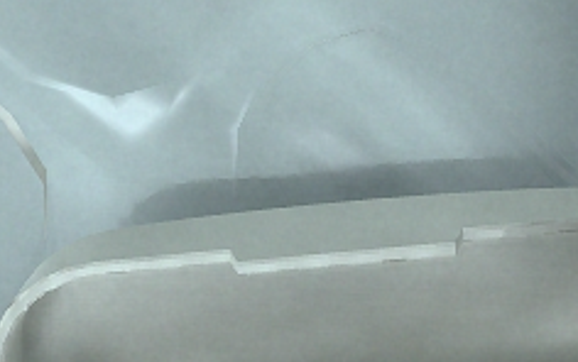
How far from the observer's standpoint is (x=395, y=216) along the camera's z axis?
0.366 ft

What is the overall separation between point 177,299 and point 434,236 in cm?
2.9

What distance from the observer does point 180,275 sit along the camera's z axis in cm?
11.9

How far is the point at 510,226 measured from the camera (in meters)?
0.106

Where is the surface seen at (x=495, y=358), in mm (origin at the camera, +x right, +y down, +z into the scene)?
(21, 19, 121)

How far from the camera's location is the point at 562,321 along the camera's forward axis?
0.118m

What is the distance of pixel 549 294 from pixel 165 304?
1.53 inches

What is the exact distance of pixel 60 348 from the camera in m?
0.120

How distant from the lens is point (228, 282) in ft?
0.393

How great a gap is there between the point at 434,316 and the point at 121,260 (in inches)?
1.29

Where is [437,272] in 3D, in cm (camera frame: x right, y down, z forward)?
(1.5, 0.9, 11.8)

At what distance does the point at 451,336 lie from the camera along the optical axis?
4.75 inches

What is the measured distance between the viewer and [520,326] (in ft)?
0.391

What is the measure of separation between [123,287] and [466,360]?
0.036m
